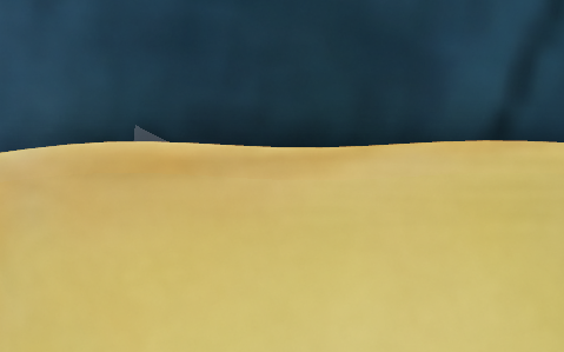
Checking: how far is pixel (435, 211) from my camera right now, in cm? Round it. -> 10 cm.
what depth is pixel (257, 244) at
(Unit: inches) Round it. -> 4 in.
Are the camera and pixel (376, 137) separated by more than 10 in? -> No.
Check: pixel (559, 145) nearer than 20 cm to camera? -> Yes.
